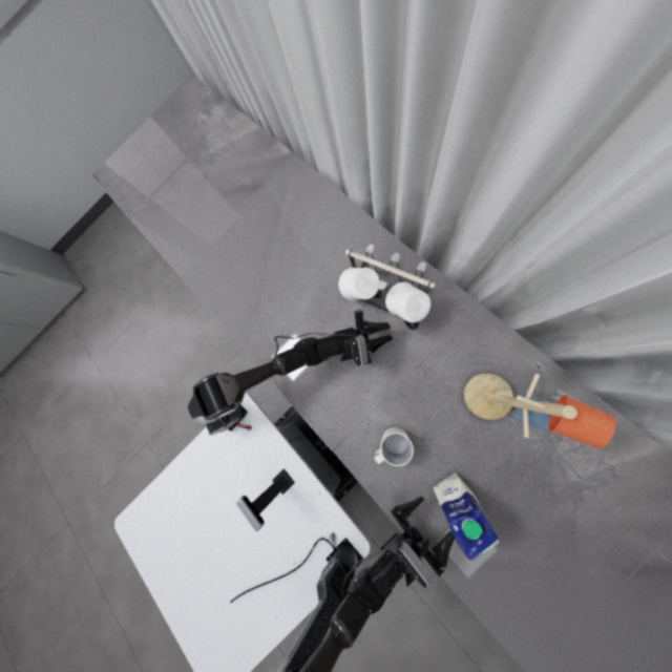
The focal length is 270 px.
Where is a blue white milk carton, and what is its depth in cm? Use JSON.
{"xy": [453, 497], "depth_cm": 63.7}
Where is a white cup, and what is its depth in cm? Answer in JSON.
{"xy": [399, 303], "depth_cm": 68.8}
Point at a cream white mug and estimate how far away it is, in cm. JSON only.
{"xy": [398, 452], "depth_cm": 76.7}
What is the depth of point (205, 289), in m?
0.985
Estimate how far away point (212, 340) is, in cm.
189.7
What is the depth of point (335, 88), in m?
0.591
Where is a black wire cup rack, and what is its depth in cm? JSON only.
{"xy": [422, 264], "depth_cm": 69.0}
